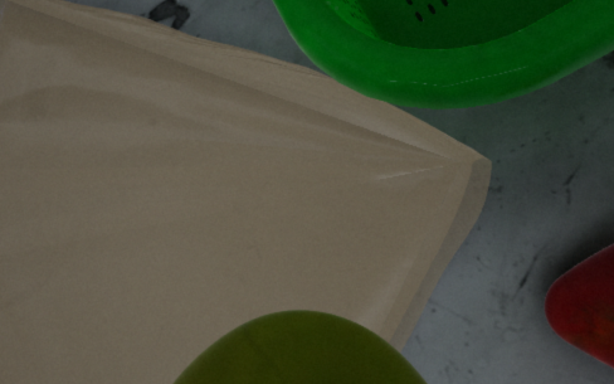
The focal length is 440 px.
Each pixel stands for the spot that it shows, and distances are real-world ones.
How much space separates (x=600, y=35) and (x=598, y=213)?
0.115 m

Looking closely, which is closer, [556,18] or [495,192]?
[556,18]

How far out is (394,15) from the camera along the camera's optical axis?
236 millimetres

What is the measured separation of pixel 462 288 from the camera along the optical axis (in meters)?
0.219

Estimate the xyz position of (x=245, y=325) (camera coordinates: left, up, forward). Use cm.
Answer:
(1.1, -2.5, 8.2)

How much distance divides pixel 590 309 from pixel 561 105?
0.096 m

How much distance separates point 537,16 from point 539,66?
0.383ft

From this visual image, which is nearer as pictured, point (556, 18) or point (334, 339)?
point (334, 339)

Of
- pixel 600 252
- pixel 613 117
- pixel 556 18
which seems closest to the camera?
pixel 556 18

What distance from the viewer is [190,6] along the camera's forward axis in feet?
0.923

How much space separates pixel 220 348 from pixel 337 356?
21 mm

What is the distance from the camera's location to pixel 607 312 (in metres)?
0.169

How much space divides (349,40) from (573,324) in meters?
0.143

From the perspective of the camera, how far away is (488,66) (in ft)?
0.406

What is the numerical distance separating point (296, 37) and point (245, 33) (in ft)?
0.437

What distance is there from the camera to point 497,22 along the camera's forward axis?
0.220 m

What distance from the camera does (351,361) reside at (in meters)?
0.076

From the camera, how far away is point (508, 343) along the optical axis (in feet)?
0.691

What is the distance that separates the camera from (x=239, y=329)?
81mm

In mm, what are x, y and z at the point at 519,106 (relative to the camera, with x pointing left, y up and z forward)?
(-104, 42, 218)

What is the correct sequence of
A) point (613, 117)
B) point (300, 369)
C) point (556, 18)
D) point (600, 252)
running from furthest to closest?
1. point (613, 117)
2. point (600, 252)
3. point (556, 18)
4. point (300, 369)

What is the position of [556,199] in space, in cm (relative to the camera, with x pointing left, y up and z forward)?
(-11.7, -0.3, 21.0)
